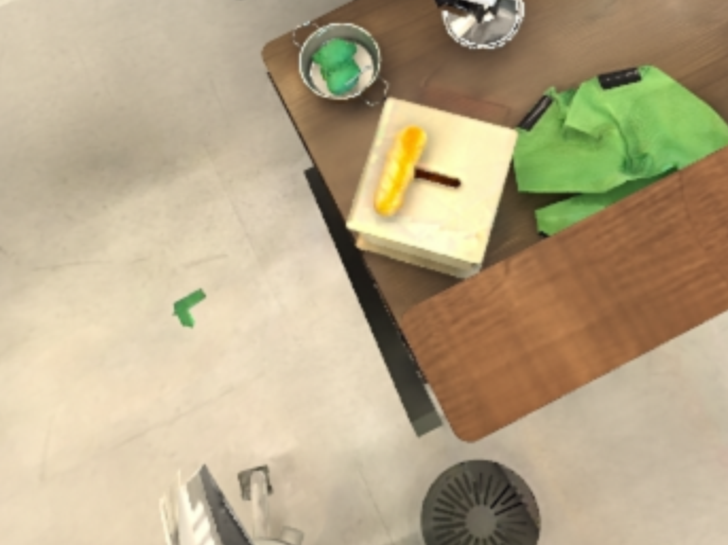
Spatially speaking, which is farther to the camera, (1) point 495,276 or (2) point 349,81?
(2) point 349,81

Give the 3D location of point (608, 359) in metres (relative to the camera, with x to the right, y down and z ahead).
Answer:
(0.240, 0.085, 0.806)

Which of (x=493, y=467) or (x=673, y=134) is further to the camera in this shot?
(x=493, y=467)

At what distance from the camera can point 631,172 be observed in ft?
3.14

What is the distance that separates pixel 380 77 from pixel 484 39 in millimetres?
131

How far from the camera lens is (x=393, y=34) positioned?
40.23 inches

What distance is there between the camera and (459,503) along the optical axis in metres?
1.59

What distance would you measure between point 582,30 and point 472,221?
1.058ft

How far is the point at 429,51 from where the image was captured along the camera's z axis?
101.4 centimetres

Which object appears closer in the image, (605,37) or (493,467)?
(605,37)

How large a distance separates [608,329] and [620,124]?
0.953ft

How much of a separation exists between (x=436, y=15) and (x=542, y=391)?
19.49 inches

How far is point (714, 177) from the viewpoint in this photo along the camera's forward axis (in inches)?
32.56

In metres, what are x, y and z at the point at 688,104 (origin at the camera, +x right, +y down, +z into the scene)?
(0.389, -0.200, 0.968)

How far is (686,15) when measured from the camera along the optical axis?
0.99 m

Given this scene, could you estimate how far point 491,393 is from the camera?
0.81 meters

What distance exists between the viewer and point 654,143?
37.29 inches
